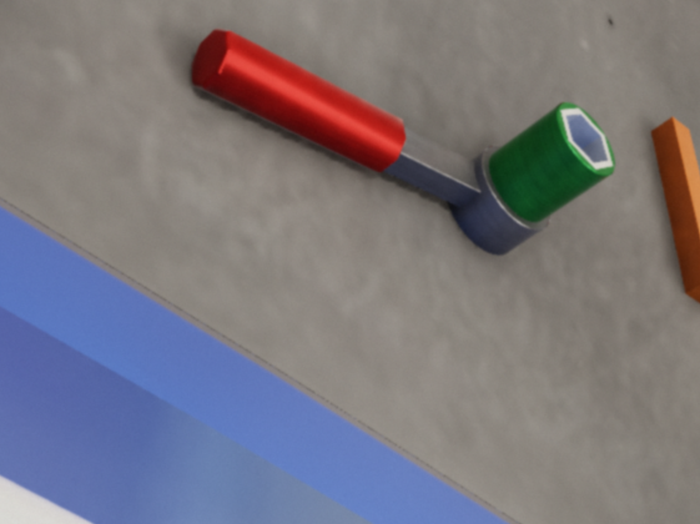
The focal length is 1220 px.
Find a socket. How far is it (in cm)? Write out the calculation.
Pixel: (563, 166)
Endpoints: (503, 199), (600, 128)
Apparent size = √((600 - 503)² + (199 - 128)²) = 120 px
Real size ≈ 3.1 cm
Depth = focal length · real size / apparent size = 1220 · 3.1 / 120 = 31.5 cm
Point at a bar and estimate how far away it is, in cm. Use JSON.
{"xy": [681, 171], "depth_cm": 41.8}
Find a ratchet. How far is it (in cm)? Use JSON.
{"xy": [325, 112], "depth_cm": 27.9}
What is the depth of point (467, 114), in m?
0.352
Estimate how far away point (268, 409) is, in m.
0.250
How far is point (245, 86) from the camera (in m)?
0.266
